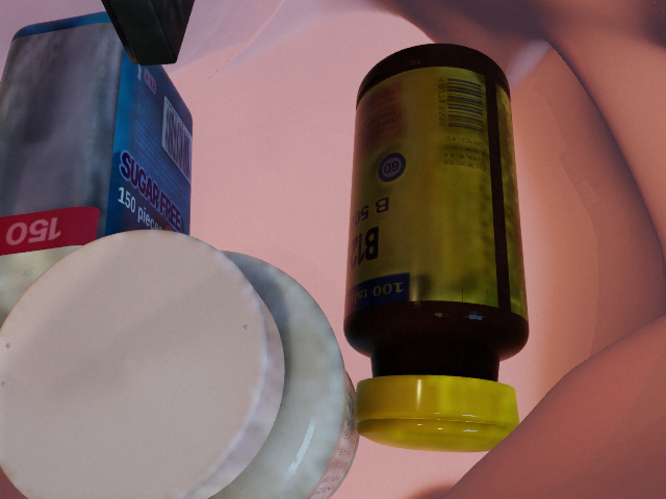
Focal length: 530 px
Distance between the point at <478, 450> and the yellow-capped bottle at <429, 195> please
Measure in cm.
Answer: 6 cm.
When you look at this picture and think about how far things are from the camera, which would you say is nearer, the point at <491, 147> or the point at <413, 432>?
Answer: The point at <413, 432>.
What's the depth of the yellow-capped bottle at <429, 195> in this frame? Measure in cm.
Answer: 13 cm.
